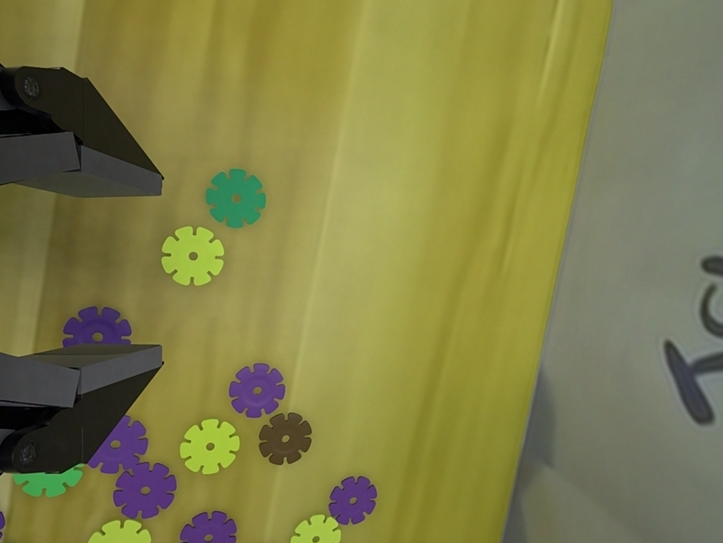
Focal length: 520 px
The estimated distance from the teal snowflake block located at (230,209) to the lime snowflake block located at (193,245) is 3 cm.
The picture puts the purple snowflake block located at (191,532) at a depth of 30 cm.
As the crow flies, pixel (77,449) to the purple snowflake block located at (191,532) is 22 cm.
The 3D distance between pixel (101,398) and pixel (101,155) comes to 6 cm.
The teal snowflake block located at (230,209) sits 29 cm from the camera.
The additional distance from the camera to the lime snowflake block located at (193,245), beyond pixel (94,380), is 16 cm.
